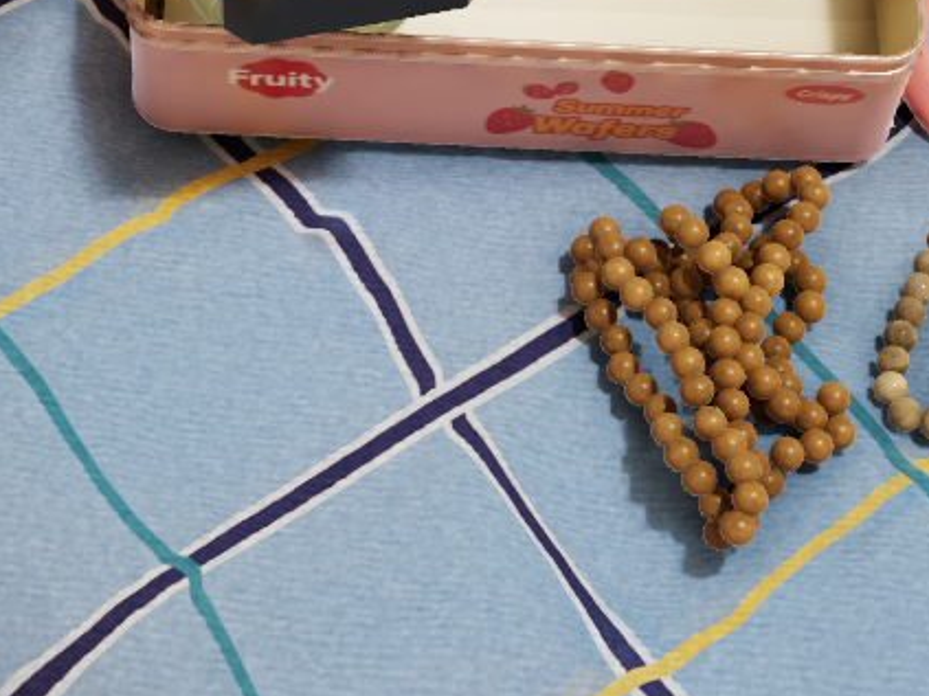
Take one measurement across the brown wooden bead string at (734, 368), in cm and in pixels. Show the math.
True size ≈ 7.0 cm
Edges: (694, 217), (769, 500)
Apparent size = √((769 − 694)² + (500 − 217)²) = 293 px
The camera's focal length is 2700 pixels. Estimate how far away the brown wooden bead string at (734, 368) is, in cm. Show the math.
Distance = focal length × true size ÷ apparent size = 2700 × 7.0 ÷ 293 = 64.5 cm
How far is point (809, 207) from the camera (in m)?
0.67
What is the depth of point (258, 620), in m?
0.62
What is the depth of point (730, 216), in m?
0.68
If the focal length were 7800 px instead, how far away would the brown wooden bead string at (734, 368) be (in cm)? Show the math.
Distance = focal length × true size ÷ apparent size = 7800 × 7.0 ÷ 293 = 186.3 cm
